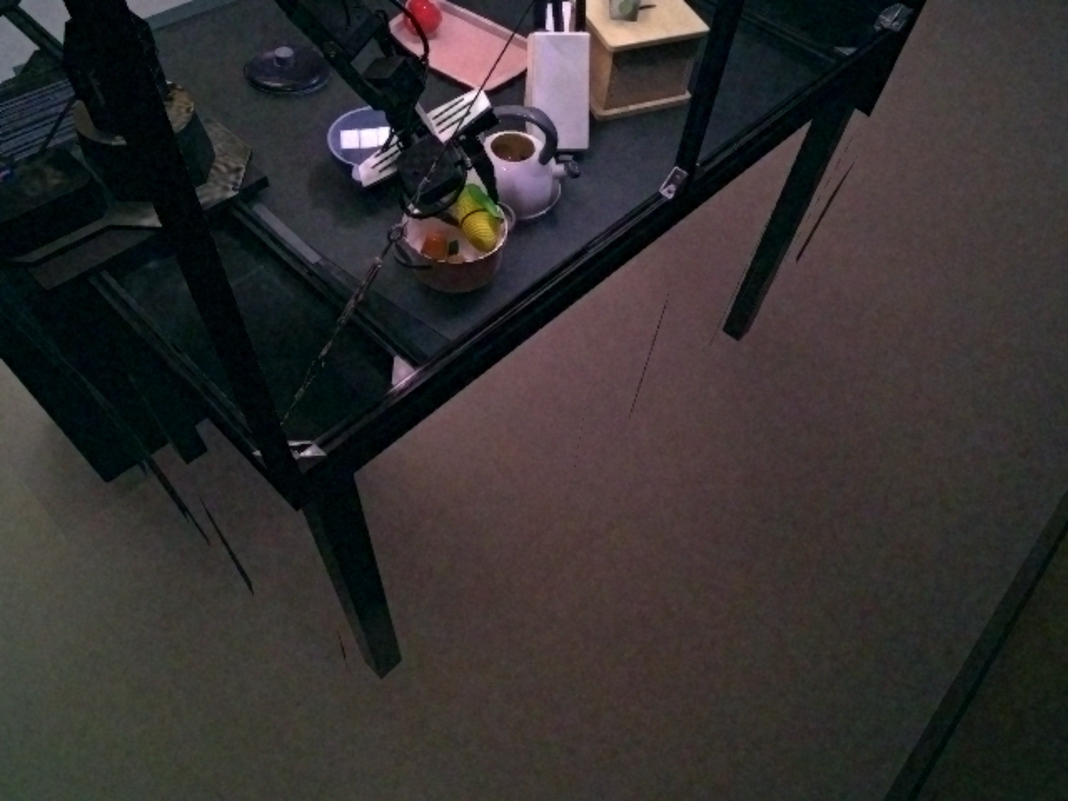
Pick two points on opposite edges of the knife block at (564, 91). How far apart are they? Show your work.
Physical span: about 8.3 cm
Edge pixels: (525, 91), (588, 92)
Span in the image = sqrt((588 - 525)^2 + (92 - 91)^2) = 63 px
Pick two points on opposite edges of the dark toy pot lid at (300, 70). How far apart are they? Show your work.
Physical span: about 12.0 cm
Edge pixels: (243, 70), (332, 70)
Span in the image = 332 - 243 = 89 px
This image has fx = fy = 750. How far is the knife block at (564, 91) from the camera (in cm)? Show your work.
Distance from the camera = focal length * physical span / span in the image = 750 * 8.3 / 63 = 98.8 cm
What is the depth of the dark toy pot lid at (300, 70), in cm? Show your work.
Distance from the camera = focal length * physical span / span in the image = 750 * 12.0 / 89 = 101.1 cm
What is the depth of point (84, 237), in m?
0.81
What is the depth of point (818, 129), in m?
1.37
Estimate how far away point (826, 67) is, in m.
1.18
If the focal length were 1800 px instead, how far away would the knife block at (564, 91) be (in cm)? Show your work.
Distance from the camera = focal length * physical span / span in the image = 1800 * 8.3 / 63 = 237.1 cm
